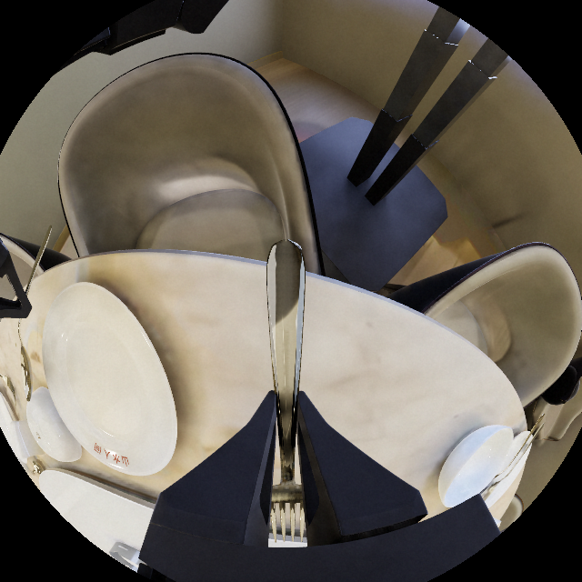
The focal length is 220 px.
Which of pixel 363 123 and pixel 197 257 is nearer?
pixel 197 257

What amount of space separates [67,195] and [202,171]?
0.315 m

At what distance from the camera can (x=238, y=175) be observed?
0.456 metres

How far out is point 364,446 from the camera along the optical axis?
0.164m

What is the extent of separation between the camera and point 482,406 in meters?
0.170

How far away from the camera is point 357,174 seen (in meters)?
0.652

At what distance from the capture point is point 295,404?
0.295ft

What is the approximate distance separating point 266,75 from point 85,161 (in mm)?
1499

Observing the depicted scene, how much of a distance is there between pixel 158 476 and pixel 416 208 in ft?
3.283

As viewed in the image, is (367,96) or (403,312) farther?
(367,96)

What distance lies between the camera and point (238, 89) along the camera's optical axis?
0.711 feet

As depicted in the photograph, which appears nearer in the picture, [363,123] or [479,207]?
[363,123]

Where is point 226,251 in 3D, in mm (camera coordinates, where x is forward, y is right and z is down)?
(487, -147, -91)

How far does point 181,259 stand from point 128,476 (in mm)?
277

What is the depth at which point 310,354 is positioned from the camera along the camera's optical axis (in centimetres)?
16.7

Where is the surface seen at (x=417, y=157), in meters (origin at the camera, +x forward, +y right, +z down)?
(0.406, 0.307, -0.323)

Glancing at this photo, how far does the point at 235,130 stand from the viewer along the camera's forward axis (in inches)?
12.29
